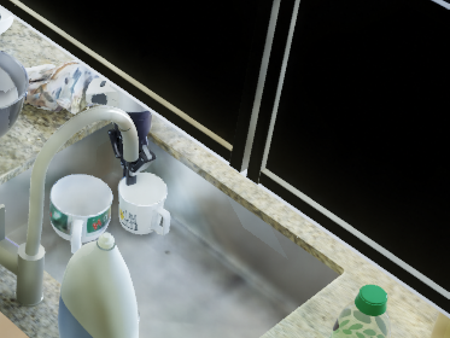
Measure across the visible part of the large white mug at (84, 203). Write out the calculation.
Real size ≈ 13.2 cm
Endpoints: (52, 225), (109, 187)
Apparent size = √((109 − 52)² + (225 − 187)²) = 69 px
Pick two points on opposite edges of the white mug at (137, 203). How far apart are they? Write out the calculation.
Real size ≈ 8.5 cm
Endpoints: (119, 204), (163, 202)
Apparent size = √((163 − 119)² + (204 − 202)²) = 44 px
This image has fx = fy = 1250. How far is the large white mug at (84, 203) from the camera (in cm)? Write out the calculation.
Depth = focal length × real size / apparent size = 1250 × 13.2 / 69 = 239.1 cm
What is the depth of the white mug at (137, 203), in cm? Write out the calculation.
Depth = focal length × real size / apparent size = 1250 × 8.5 / 44 = 241.5 cm
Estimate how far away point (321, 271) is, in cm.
221.4
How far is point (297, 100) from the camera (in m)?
1.35
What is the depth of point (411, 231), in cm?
130.0
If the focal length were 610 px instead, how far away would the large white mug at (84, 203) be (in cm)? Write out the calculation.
Depth = focal length × real size / apparent size = 610 × 13.2 / 69 = 116.7 cm
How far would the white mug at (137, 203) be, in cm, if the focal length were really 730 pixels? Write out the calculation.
Depth = focal length × real size / apparent size = 730 × 8.5 / 44 = 141.0 cm
